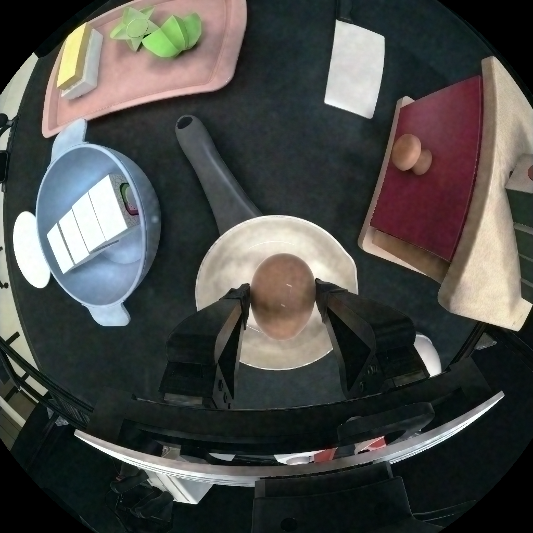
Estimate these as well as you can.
Question: To grasp the egg located at x=293, y=302, what opening width is needed? A rough figure will do. Spell it out.
Answer: four centimetres

Question: Camera distance of the cleaver located at x=350, y=59? A rough figure will do. Spell it out.
Answer: eleven centimetres

